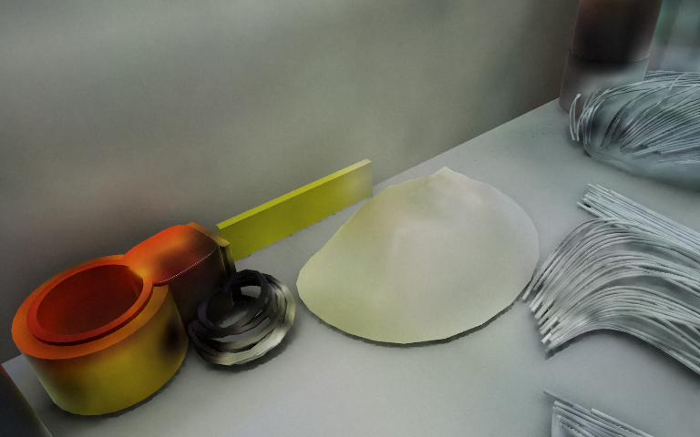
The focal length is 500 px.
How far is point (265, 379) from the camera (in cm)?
29.6
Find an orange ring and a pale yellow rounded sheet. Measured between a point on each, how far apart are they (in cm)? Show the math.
Orange ring: pixel (108, 358), depth: about 25.9 cm
Pale yellow rounded sheet: pixel (424, 270), depth: about 31.9 cm
Gap in the image plane: about 17.8 cm
Depth gap = 31.9 - 25.9 = 6.0 cm
Distance = sqrt(gap in the image plane^2 + depth gap^2) = sqrt(17.8^2 + 6.0^2) = 18.8 cm
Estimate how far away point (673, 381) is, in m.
0.279
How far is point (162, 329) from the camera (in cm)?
28.2
